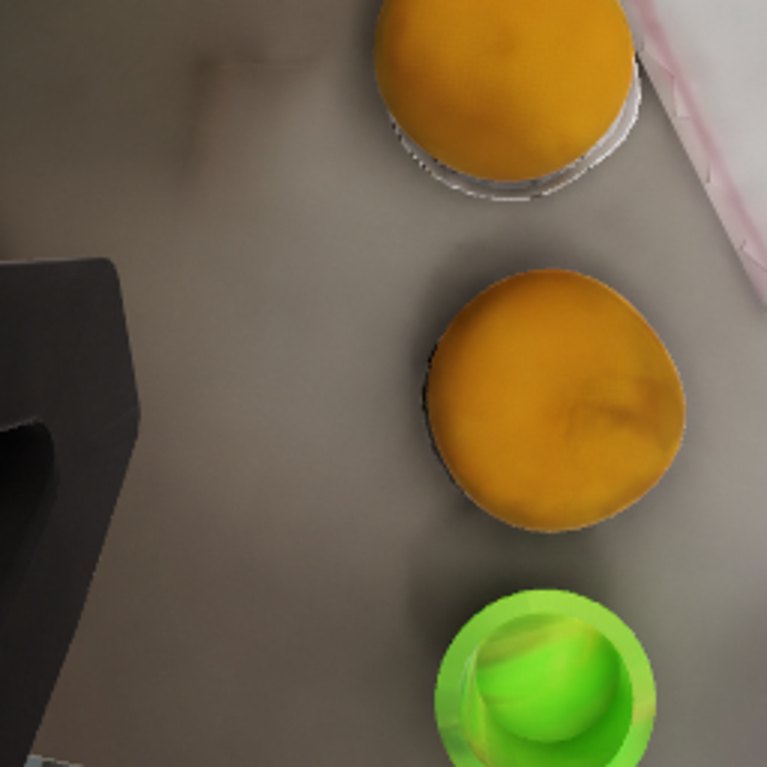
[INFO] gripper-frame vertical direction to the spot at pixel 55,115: down
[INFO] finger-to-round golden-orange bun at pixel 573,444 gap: 30.6 centimeters
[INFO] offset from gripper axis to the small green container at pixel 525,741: left 2.6 centimeters, down 27.5 centimeters
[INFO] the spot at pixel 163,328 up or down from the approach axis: down
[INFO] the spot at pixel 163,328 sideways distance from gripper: left 15.5 centimeters
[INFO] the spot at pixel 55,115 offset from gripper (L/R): left 19.4 centimeters
